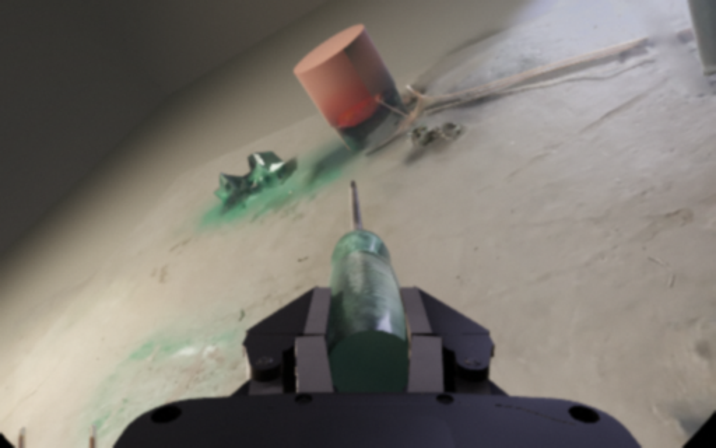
What's the distance between the spot at pixel (249, 343) and the spot at pixel (467, 430)? (in centimeters) Leave out the unit.
7.4
Give me the direct distance from the spot at pixel (383, 416) to the spot at pixel (574, 405). (in centimeters) Leave out the unit.
3.2
If I'm looking through this camera, how far away is the spot at pixel (249, 343)? (in centimeters) Leave out the unit.
13.6
